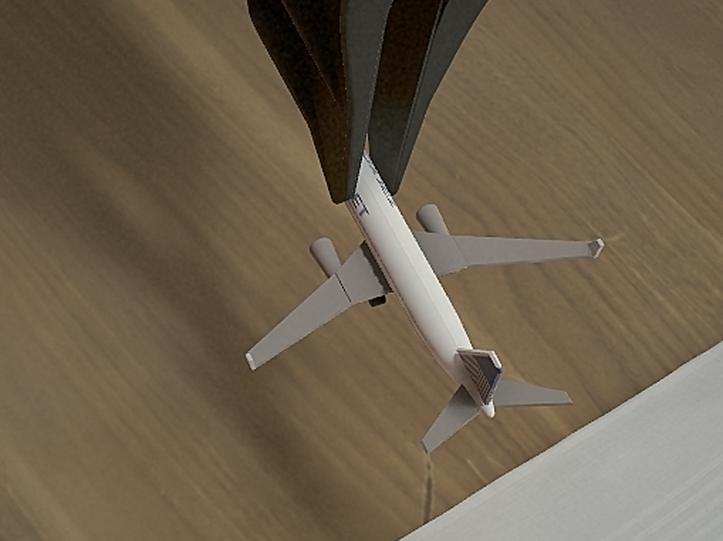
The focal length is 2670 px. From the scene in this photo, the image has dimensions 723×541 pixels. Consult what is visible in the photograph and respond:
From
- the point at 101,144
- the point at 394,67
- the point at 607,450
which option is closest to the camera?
the point at 394,67

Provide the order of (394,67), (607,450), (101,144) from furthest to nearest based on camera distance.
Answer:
(101,144), (607,450), (394,67)

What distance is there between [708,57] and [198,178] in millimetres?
224

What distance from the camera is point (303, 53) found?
0.920 meters

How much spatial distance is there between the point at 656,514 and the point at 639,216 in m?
0.146

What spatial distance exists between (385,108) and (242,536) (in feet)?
0.532

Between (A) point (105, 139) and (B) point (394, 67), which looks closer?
(B) point (394, 67)

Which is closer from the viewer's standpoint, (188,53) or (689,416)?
(689,416)

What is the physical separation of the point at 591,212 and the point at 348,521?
18.0cm

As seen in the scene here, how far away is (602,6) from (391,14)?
243 millimetres

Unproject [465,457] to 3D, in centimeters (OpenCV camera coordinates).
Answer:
(3.8, 6.9, 98.0)

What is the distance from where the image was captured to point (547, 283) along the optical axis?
3.398 feet

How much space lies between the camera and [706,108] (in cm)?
110.0

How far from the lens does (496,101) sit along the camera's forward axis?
1096 millimetres

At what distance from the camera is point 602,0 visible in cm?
113.7

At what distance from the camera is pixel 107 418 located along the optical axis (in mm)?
982

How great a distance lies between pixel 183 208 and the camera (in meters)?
1.049

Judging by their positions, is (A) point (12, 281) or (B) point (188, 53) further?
(B) point (188, 53)

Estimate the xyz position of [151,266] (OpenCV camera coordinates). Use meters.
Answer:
(-0.081, -0.002, 1.029)

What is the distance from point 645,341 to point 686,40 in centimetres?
16.4

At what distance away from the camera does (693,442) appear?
981 millimetres

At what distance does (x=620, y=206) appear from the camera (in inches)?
41.86

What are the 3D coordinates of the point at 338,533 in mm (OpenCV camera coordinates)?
(-8, 94, 956)
